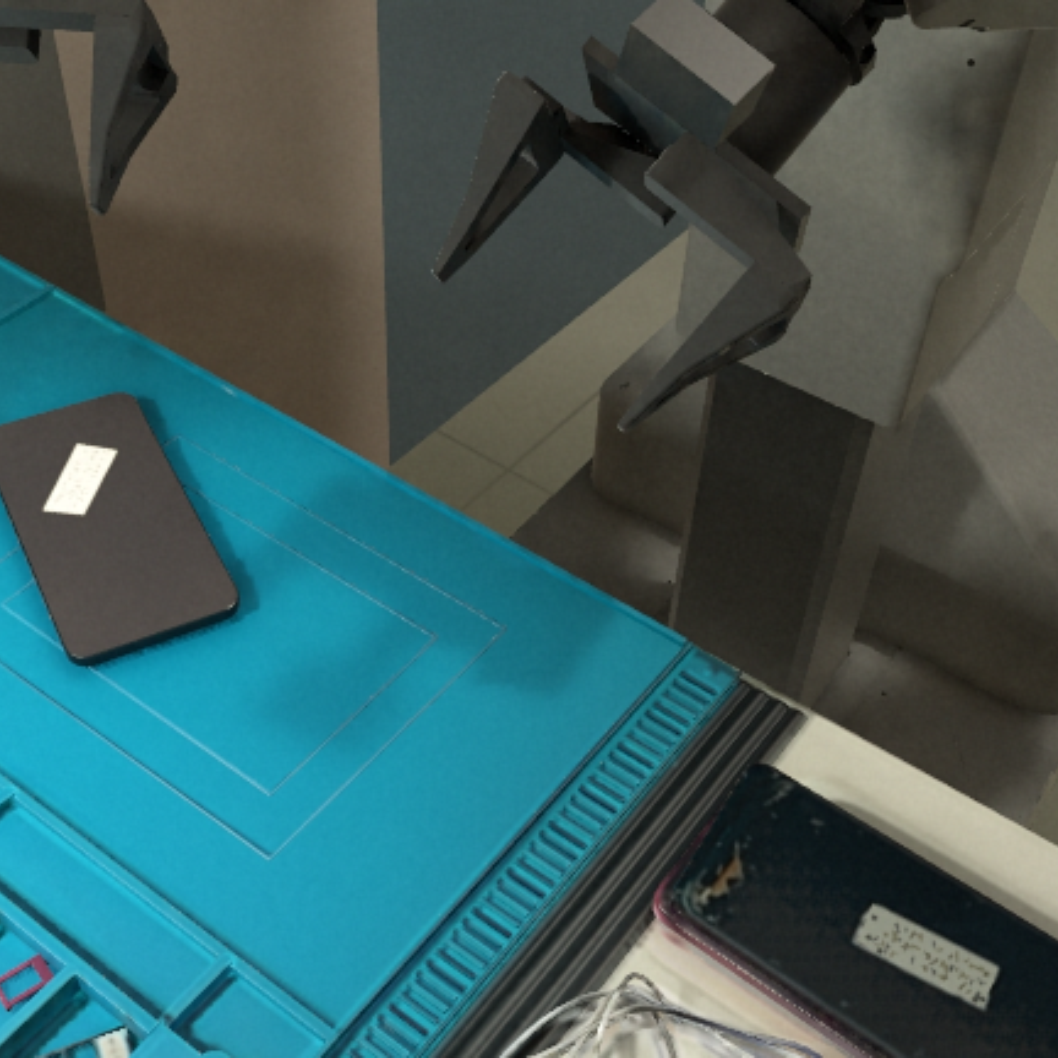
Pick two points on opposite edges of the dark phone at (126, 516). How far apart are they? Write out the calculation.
Real size ≈ 7.6 cm
Edges: (26, 558), (185, 492)
Apparent size = √((185 - 26)² + (558 - 492)²) = 172 px
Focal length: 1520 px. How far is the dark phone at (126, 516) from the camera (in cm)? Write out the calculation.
Distance from the camera = focal length · real size / apparent size = 1520 · 7.6 / 172 = 67.2 cm
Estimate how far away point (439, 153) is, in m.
1.574
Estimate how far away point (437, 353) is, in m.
1.758
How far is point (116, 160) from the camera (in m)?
0.672
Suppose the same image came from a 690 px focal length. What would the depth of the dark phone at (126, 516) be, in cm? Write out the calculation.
Distance from the camera = focal length · real size / apparent size = 690 · 7.6 / 172 = 30.5 cm
